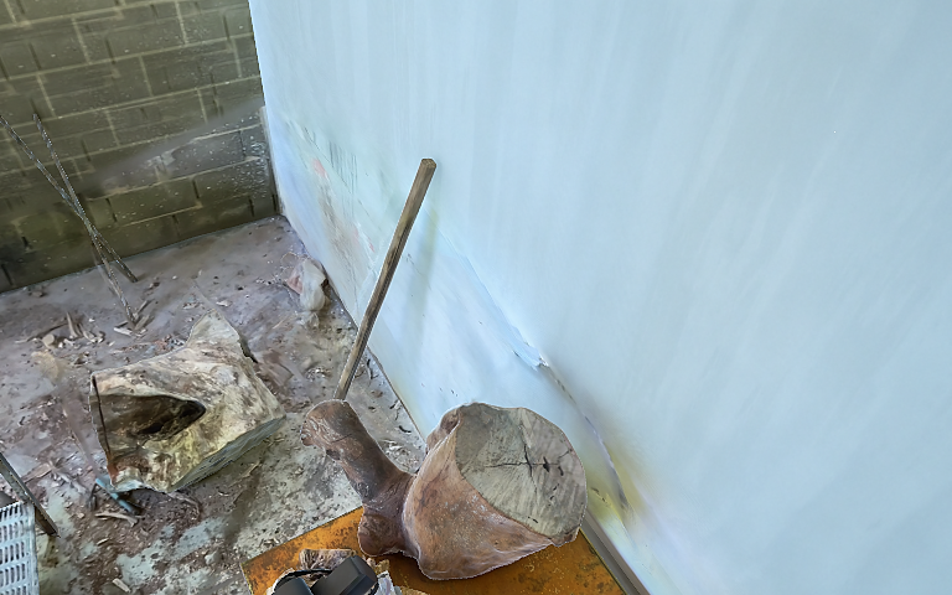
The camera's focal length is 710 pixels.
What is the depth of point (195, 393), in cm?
252.1
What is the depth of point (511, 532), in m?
1.43
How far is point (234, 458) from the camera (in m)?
2.75
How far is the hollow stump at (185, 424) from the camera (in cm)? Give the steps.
Real span ≈ 48.7 cm
Edge pixels: (150, 358), (211, 473)
Apparent span = √((211 − 150)² + (473 − 358)²) = 130 px
Depth = focal length × real span / apparent span = 710 × 48.7 / 130 = 266.0 cm
